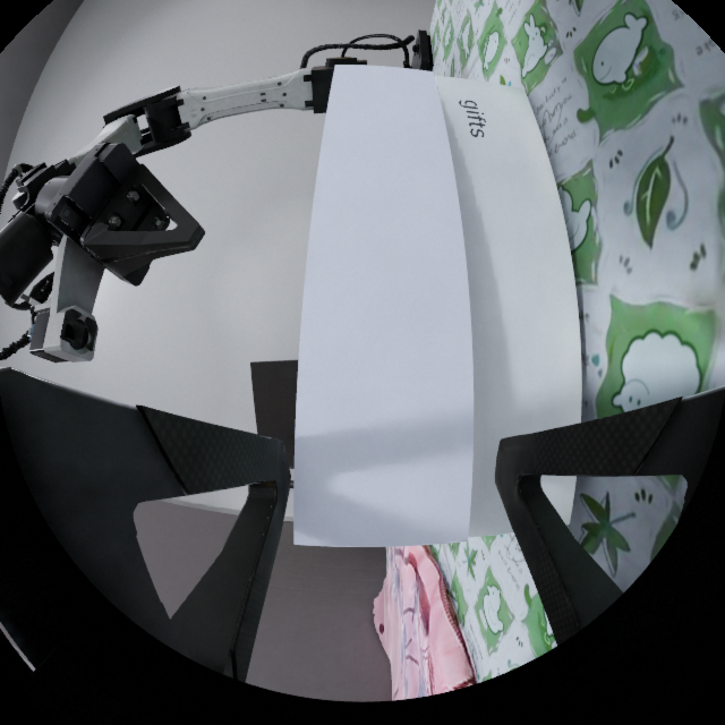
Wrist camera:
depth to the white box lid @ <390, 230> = 9.1 centimetres
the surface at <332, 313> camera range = 8.5 centimetres
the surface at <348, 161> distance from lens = 9.5 centimetres
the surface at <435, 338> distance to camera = 8.6 centimetres
